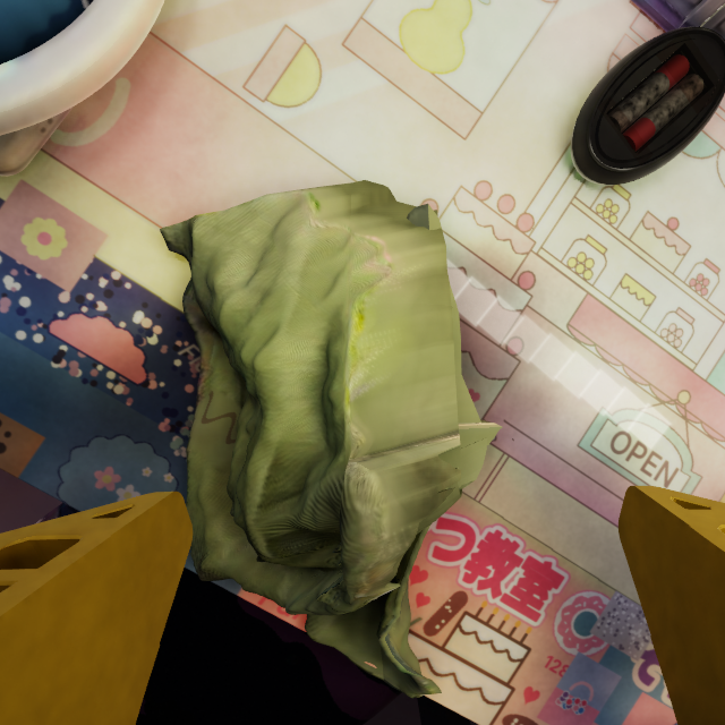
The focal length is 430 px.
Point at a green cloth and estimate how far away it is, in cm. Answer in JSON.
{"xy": [355, 476], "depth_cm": 12.7}
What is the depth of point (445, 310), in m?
0.17
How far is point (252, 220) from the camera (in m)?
0.16
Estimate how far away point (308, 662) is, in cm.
45.2
